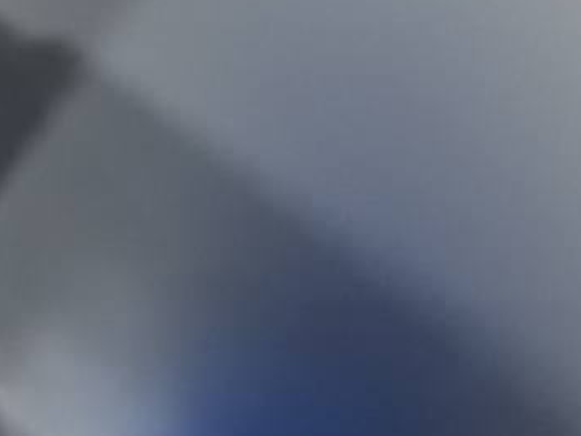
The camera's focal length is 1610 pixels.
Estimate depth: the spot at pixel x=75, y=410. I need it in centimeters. 8.9 cm
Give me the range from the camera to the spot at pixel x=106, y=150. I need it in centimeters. 8.9 cm
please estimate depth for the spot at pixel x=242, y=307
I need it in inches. 3.4 in
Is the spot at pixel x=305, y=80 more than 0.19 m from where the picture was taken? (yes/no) No
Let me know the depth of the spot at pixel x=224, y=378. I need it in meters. 0.087 m
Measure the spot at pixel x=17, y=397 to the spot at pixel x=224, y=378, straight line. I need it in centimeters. 1.1 cm
